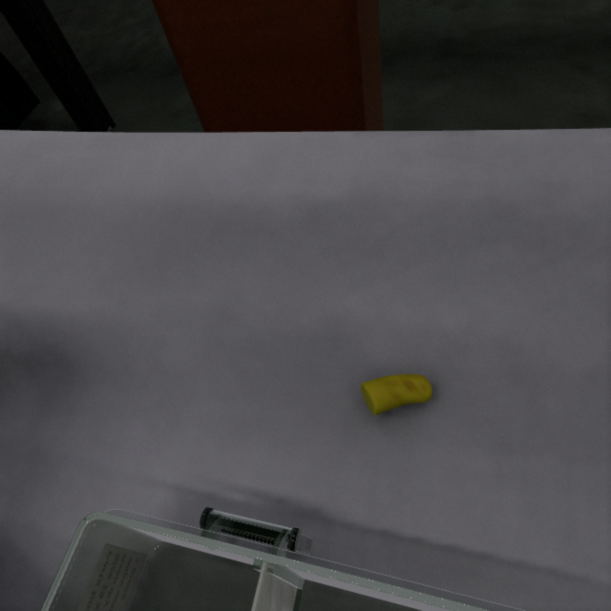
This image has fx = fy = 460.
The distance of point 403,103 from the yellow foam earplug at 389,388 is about 1.3 m.
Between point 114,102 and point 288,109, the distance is 1.5 m.
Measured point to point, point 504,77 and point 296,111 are 1.2 m apart.
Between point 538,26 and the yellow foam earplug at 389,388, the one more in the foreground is the yellow foam earplug at 389,388.
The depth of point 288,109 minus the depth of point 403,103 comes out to -1.0 m.
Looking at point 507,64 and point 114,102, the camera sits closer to point 507,64.
